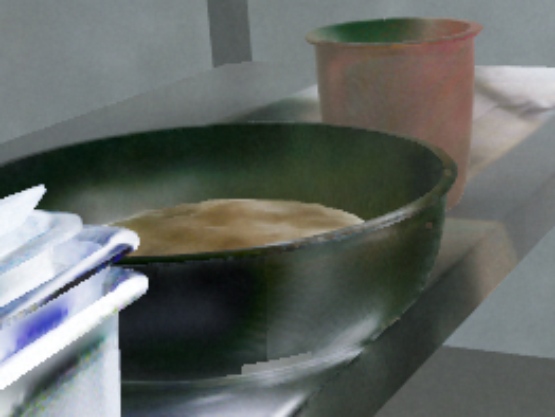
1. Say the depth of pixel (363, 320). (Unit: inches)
Approximately 23.7 in.
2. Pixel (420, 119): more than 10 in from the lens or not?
Yes.
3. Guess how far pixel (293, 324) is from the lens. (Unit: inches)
Approximately 22.7 in.
